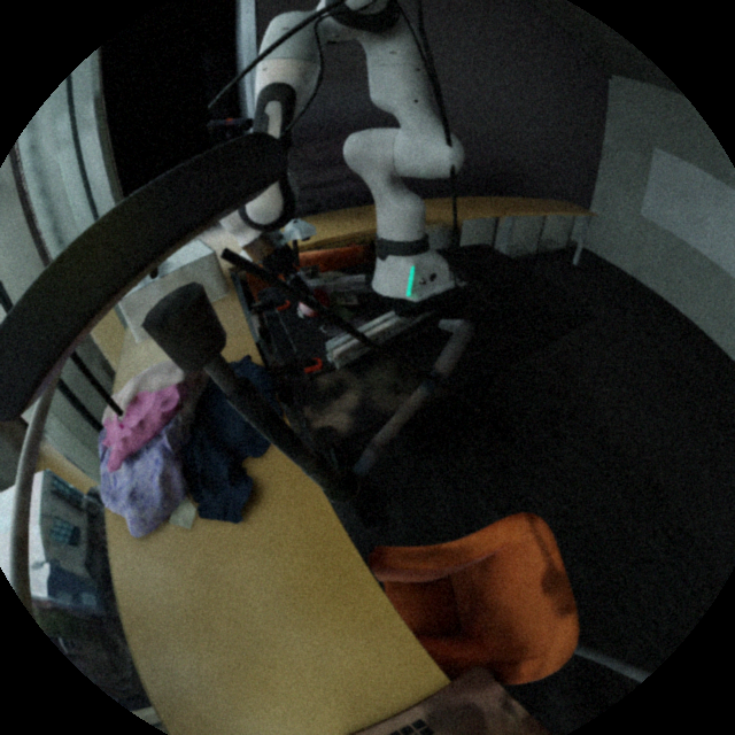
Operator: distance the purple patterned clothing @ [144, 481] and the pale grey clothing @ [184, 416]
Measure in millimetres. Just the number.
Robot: 142
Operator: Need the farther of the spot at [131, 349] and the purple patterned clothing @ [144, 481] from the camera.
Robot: spot at [131, 349]
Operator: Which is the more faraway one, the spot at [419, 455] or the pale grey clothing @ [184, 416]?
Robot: spot at [419, 455]
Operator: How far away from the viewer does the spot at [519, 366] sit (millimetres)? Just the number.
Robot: 1645
